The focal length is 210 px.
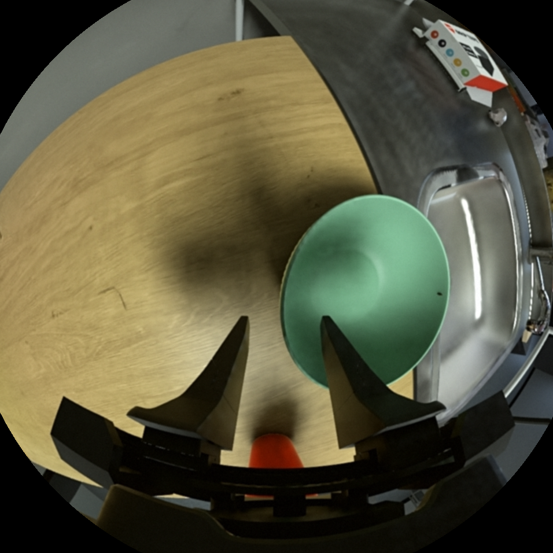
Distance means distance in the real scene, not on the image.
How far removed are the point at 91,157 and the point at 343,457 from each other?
528 millimetres

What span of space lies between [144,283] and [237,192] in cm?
12.2

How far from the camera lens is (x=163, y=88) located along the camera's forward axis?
5.93 inches

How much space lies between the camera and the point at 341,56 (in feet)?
0.577

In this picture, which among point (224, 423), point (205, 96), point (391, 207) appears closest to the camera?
point (224, 423)

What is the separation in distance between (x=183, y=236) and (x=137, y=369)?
15.4cm

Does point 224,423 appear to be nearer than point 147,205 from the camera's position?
Yes

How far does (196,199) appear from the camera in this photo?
17.5 centimetres

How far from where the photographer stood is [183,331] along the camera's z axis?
0.187m

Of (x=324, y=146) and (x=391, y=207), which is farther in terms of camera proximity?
(x=324, y=146)

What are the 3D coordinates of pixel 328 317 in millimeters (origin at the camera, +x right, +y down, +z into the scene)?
(28, 23, 113)

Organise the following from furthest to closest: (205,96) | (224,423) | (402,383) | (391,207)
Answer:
(402,383) > (205,96) > (391,207) > (224,423)

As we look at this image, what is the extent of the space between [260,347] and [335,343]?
4.60 inches

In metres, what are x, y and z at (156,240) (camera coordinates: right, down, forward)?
(-0.111, -0.033, 0.174)

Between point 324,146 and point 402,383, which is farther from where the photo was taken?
point 402,383

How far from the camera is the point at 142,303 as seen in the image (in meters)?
0.179

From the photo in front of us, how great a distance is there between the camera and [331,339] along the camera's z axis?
0.324 ft

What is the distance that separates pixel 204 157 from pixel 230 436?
0.213m

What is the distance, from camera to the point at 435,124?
0.204m

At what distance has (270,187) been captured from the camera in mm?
182

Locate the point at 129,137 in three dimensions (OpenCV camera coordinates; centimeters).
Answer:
(-15.7, -14.6, 15.5)

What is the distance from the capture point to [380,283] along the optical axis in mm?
199

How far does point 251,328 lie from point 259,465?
0.151m
